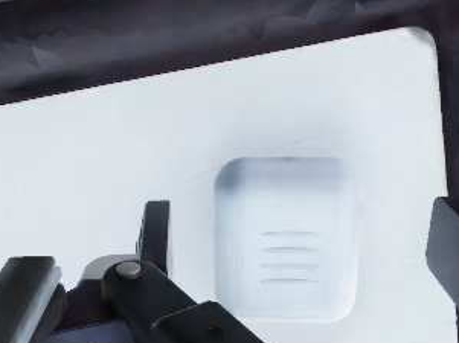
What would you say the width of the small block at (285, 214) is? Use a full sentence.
The width of the small block at (285, 214) is 4cm.
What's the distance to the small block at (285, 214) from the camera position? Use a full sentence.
The small block at (285, 214) has a depth from the camera of 16cm.
